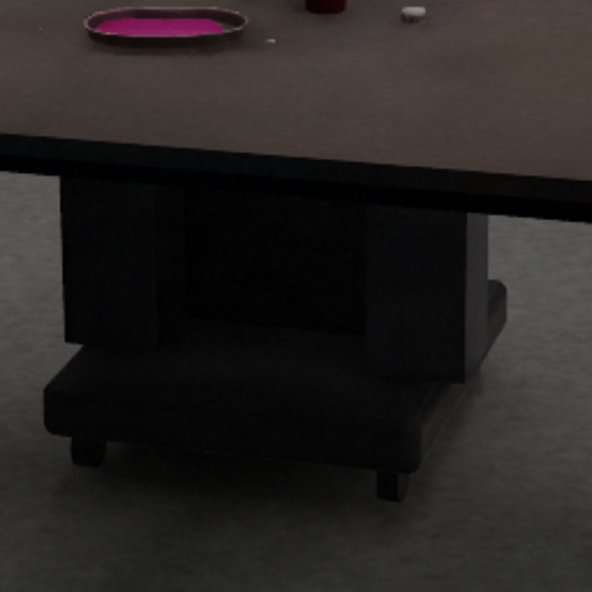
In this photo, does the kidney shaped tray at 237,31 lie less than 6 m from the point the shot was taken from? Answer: Yes
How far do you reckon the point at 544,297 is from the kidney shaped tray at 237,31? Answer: 1.39 m
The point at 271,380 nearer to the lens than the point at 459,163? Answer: No
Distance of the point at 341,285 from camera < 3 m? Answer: No
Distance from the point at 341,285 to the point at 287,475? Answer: 0.29 m
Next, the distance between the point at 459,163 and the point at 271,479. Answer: 1.13 m
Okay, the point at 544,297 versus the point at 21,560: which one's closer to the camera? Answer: The point at 21,560
